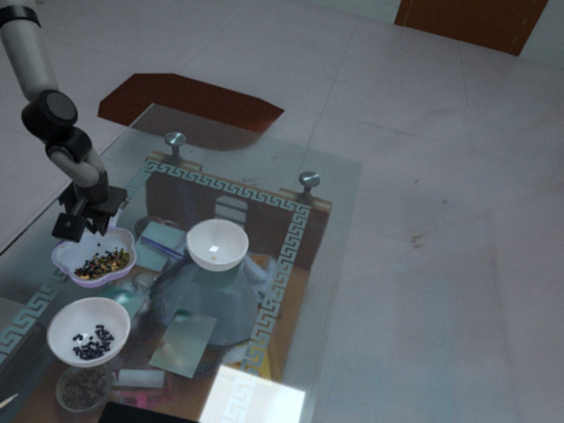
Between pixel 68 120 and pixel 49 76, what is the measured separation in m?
0.074

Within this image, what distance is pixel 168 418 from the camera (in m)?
0.674

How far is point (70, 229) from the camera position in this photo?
742 mm

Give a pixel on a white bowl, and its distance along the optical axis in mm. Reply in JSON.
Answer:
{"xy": [72, 319], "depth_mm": 747}

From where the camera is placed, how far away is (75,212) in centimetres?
75.7

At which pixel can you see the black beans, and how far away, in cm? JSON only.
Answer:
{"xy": [76, 349], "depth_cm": 72.0}

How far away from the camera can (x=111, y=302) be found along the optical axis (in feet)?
2.478

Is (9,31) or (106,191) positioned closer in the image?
(9,31)

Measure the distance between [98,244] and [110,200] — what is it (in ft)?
0.436

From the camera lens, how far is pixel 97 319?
766 mm

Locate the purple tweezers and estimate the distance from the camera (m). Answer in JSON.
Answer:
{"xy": [145, 239], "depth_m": 0.934}

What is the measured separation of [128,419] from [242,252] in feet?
1.191

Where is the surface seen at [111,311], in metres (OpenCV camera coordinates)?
(-0.288, 0.168, 0.764)

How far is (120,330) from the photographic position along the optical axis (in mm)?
754

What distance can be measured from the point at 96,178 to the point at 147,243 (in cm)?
20.5

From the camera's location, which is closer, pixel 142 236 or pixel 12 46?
pixel 12 46

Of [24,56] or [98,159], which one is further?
[98,159]

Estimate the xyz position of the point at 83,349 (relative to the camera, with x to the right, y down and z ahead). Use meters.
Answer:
(-0.321, 0.224, 0.732)

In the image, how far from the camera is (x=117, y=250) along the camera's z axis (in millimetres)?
904

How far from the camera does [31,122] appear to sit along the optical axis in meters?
0.691

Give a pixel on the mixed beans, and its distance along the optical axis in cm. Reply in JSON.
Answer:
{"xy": [89, 275], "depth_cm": 83.7}
